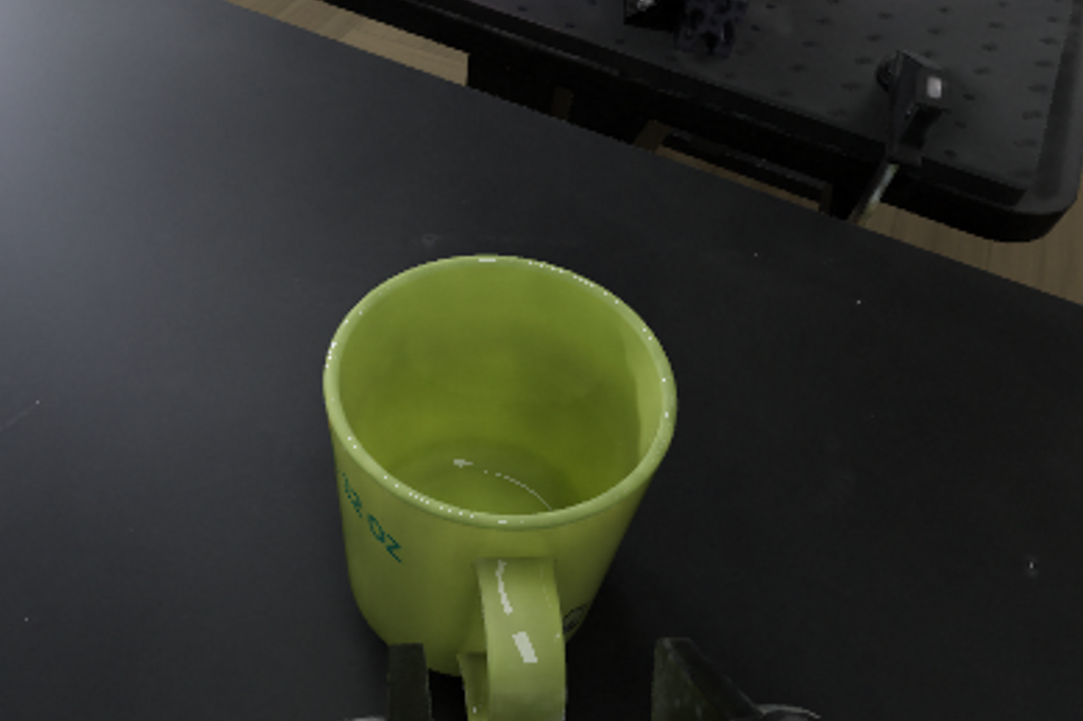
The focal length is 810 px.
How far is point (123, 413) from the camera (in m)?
0.30
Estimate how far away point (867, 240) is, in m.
0.38
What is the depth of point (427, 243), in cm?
36.5
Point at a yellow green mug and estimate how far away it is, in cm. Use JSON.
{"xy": [432, 441], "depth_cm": 28.0}
